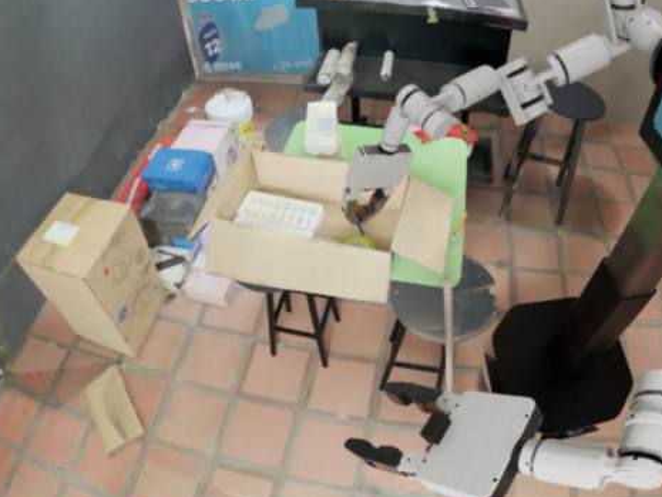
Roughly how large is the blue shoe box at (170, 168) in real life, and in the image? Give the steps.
Physical size ~ 34.8 cm
Endpoints: (143, 168), (213, 170)
Size in pixels = sqrt((213 - 143)**2 + (170 - 168)**2) = 70 px
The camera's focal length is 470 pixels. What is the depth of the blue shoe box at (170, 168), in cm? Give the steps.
Depth = focal length * physical size / size in pixels = 470 * 34.8 / 70 = 233.7 cm
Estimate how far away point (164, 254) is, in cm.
212.9
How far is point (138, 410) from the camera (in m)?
1.685
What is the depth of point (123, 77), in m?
2.568
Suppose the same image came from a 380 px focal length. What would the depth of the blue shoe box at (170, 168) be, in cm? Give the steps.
Depth = focal length * physical size / size in pixels = 380 * 34.8 / 70 = 188.9 cm
